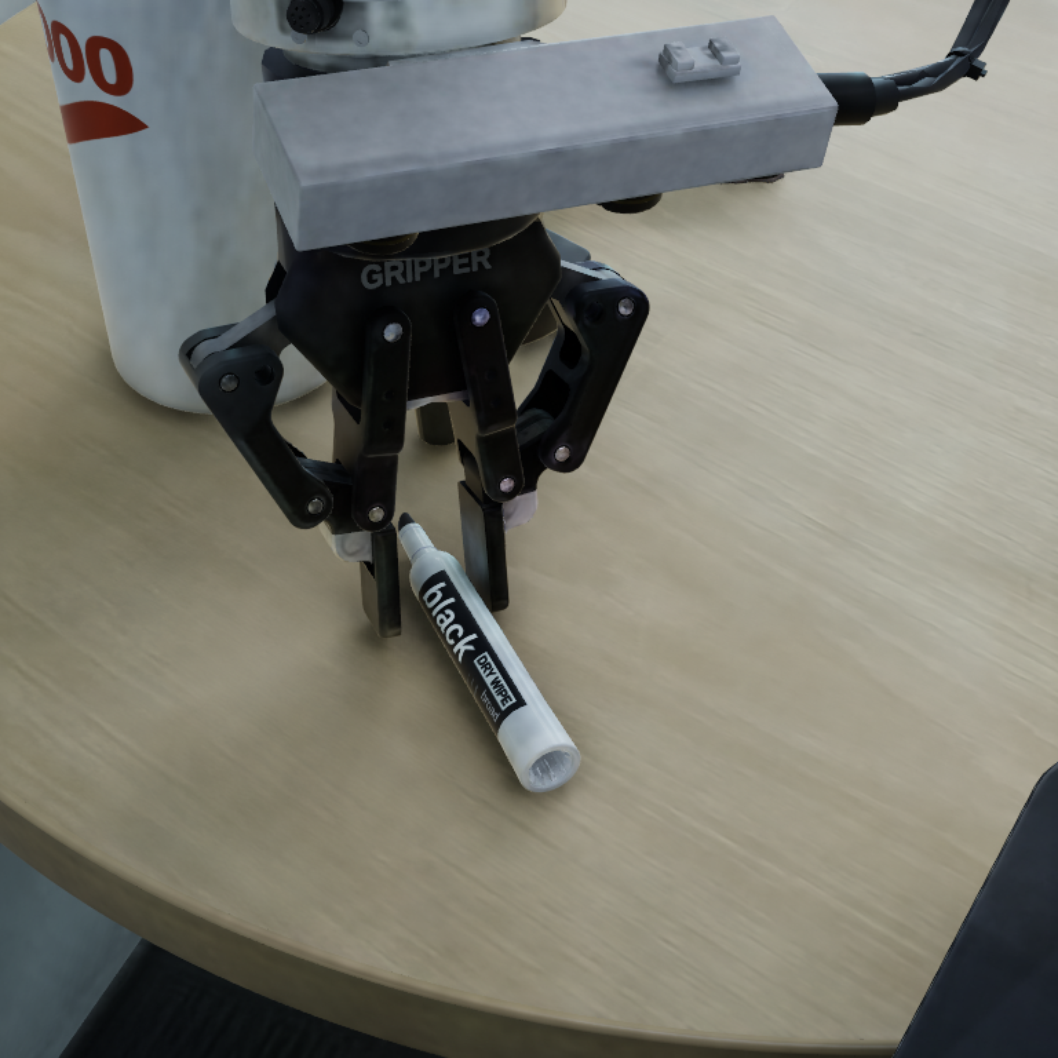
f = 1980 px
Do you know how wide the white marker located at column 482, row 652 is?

1.7 centimeters.

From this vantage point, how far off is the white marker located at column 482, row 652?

57.6 centimeters.

